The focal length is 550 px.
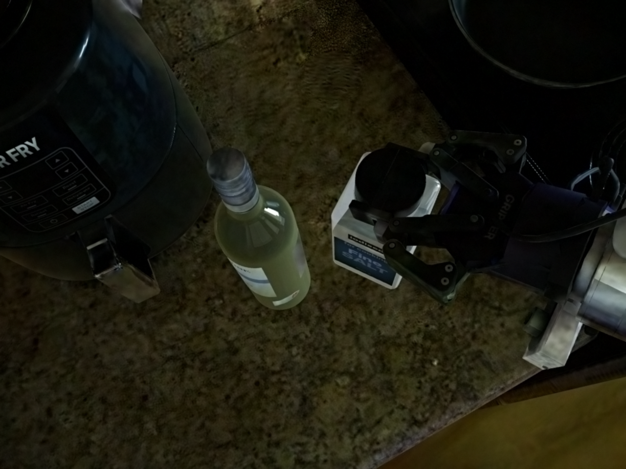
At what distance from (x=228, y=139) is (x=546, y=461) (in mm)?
1210

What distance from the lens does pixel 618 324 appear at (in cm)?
33.8

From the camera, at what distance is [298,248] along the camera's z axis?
0.53 m

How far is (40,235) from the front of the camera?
519 mm

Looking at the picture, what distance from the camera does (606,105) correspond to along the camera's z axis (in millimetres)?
675

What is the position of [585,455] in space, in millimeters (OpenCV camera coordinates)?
(701, 568, 1418)

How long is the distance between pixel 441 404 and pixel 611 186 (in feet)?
1.08

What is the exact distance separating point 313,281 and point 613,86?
1.453 feet

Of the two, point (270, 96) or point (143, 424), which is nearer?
point (143, 424)

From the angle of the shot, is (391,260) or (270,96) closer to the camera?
(391,260)

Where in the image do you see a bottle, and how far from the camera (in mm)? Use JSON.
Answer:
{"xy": [248, 244], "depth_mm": 468}

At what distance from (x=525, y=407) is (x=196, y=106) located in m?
1.19

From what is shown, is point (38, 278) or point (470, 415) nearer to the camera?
point (38, 278)

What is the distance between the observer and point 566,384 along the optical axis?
816 millimetres

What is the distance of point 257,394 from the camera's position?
0.64 meters

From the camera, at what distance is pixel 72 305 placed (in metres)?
0.69

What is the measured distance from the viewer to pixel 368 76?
775 mm

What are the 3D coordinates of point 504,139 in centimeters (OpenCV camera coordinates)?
(14.5, -7.2, 41.7)
